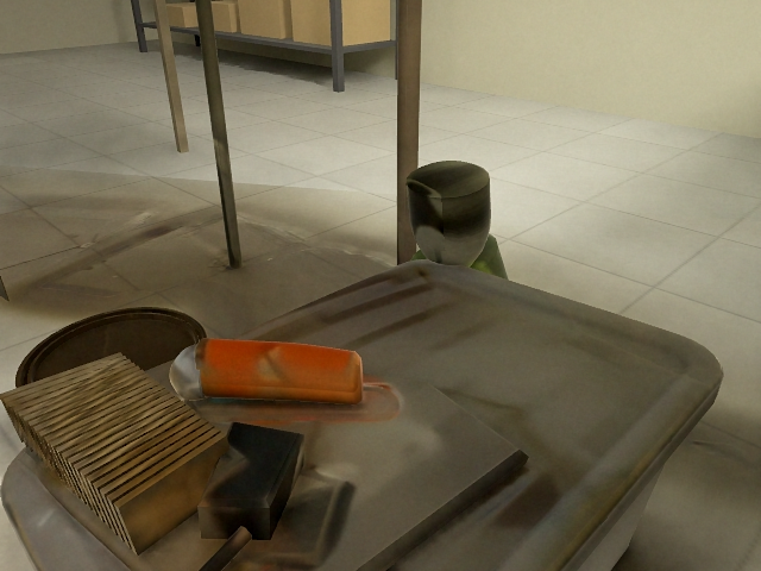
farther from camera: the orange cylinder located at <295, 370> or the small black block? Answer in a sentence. The orange cylinder, it's more distant.
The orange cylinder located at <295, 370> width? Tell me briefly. 1.6 inches
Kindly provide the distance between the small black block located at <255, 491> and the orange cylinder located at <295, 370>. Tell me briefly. Estimated: 4.1 inches.
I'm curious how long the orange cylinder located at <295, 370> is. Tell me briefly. Around 4.5 inches, longest side.
